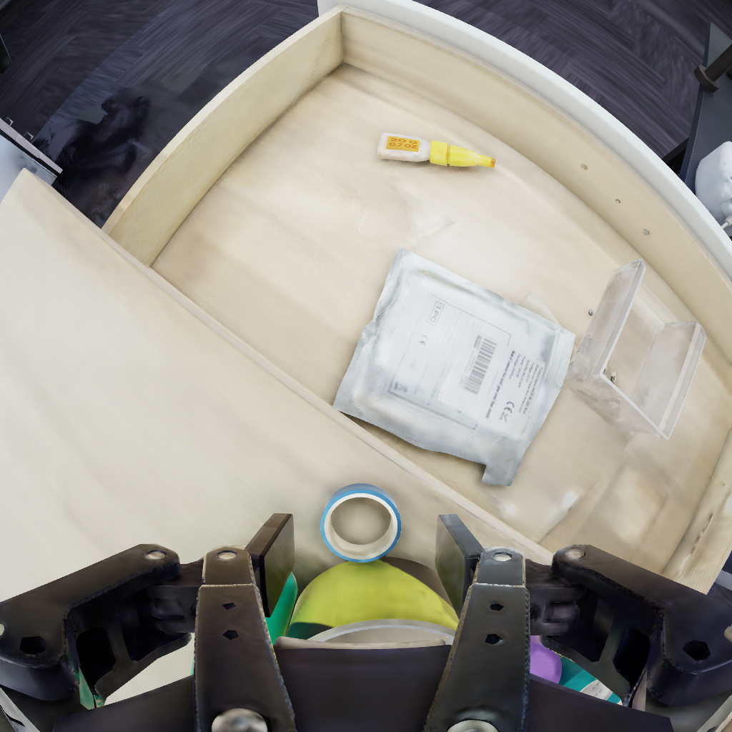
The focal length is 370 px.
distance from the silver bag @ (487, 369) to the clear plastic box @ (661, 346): 210 millimetres
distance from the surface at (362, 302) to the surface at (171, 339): 185 millimetres
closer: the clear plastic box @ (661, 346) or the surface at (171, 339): the surface at (171, 339)
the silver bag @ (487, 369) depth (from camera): 302 millimetres
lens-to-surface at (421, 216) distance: 324 millimetres
